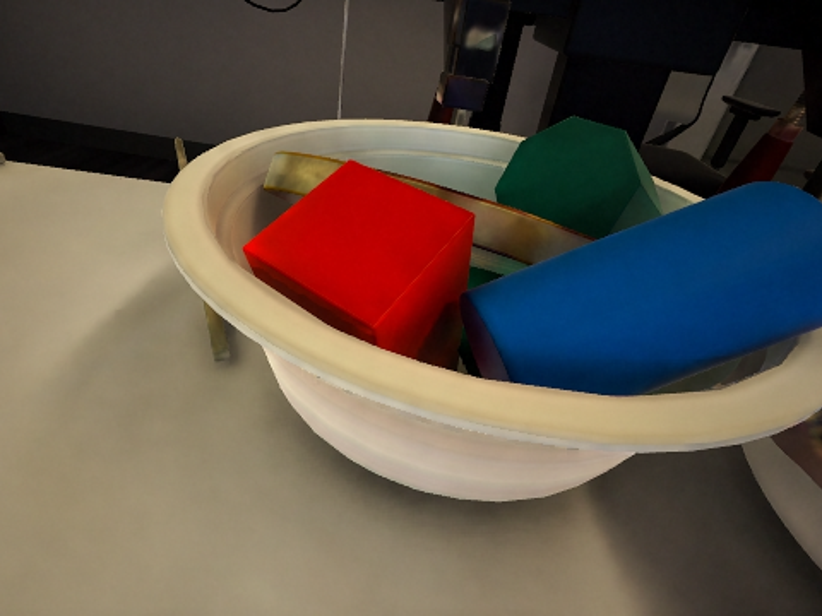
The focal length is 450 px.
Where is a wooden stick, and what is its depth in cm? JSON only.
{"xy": [216, 339], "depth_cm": 14.2}
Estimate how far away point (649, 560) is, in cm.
10.6
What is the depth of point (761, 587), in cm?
10.4
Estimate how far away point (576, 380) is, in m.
0.072
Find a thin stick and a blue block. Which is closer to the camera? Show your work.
Thin stick: at (0, 158), depth ≈ 24.0 cm
Blue block: at (682, 291), depth ≈ 7.2 cm
Depths: 7.2 < 24.0
Closer: blue block
